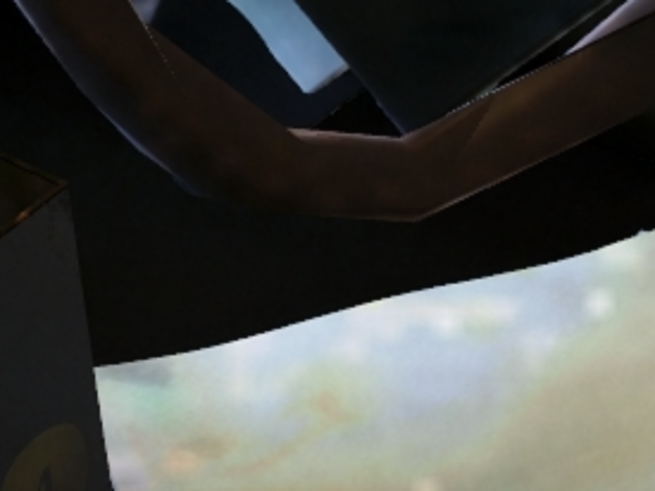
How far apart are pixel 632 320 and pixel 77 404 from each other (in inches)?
5.58

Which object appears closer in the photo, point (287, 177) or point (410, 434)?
point (287, 177)

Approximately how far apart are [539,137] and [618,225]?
0.471 metres

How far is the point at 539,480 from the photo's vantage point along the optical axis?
658 millimetres

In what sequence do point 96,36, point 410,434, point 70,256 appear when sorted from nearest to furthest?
point 96,36, point 70,256, point 410,434

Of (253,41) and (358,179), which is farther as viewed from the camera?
(253,41)

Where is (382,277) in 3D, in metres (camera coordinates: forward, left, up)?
(0.717, -0.008, -0.005)

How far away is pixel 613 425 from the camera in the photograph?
2.186 feet

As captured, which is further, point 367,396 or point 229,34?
point 367,396

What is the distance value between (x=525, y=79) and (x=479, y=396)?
1.388 ft

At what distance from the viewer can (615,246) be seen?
706 mm

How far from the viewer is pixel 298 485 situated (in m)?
0.663

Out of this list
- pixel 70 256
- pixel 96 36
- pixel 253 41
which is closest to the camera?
pixel 96 36

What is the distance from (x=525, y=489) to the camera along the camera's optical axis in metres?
0.656

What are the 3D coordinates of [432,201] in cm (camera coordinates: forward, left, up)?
(24.8, -0.6, 0.2)

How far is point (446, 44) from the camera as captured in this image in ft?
1.183

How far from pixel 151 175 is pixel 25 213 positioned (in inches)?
7.80

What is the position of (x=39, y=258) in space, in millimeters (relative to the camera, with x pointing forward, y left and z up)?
(551, 34, -2)

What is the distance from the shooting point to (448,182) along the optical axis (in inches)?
9.82

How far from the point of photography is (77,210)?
0.738m

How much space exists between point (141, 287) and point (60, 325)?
0.163 meters

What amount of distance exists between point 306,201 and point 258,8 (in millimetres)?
144

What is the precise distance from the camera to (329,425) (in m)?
0.674
